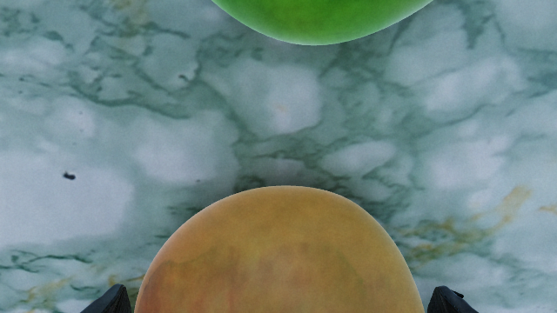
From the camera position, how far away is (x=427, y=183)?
10.7 centimetres

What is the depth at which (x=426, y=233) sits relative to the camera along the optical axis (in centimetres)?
11.2

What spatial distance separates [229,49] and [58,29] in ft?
0.166

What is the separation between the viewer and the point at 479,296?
0.119 meters

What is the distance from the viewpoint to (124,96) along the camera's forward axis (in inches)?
3.86

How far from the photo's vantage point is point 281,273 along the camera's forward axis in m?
0.055

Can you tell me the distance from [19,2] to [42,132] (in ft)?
0.126

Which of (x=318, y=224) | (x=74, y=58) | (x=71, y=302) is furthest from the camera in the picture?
(x=71, y=302)

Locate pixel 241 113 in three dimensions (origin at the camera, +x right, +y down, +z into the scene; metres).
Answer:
(-0.012, -0.014, 0.100)

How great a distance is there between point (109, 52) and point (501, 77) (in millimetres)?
121

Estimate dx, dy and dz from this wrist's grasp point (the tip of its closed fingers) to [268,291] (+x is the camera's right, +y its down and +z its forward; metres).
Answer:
(-0.002, -0.023, -0.043)

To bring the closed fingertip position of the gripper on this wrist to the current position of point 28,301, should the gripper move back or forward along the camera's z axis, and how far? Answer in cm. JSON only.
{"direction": "forward", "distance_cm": 2.1}

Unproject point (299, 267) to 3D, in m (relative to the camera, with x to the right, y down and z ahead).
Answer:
(0.004, 0.020, 0.056)

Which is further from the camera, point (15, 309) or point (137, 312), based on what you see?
point (15, 309)

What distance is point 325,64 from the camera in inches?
3.78

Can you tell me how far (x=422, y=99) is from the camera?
0.099 metres

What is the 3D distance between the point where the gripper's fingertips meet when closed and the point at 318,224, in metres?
0.047

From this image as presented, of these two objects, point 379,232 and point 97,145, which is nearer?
point 379,232

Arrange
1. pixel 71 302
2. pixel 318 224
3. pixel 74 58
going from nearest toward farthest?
pixel 318 224 → pixel 74 58 → pixel 71 302

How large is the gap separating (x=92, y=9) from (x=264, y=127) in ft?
0.199

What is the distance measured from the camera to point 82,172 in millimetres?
104

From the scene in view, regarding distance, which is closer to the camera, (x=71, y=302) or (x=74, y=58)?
(x=74, y=58)

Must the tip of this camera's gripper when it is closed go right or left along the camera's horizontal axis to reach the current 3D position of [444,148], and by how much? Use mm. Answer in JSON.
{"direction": "right", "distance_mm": 54}

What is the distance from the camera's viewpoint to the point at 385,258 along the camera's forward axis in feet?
0.214

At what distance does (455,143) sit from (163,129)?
0.095 metres

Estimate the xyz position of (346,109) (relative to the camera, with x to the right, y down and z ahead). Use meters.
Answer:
(0.022, -0.015, 0.100)

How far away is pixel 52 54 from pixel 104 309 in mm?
75
